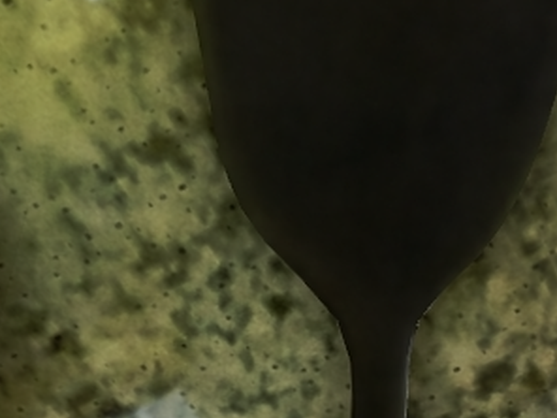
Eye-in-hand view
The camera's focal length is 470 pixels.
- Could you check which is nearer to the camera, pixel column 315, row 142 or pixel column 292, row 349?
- Pixel column 315, row 142
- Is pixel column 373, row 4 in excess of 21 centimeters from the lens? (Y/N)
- N
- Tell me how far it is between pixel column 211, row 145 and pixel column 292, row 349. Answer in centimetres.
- 7.6 centimeters
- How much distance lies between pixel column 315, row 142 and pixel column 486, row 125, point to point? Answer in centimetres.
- 4.8 centimeters
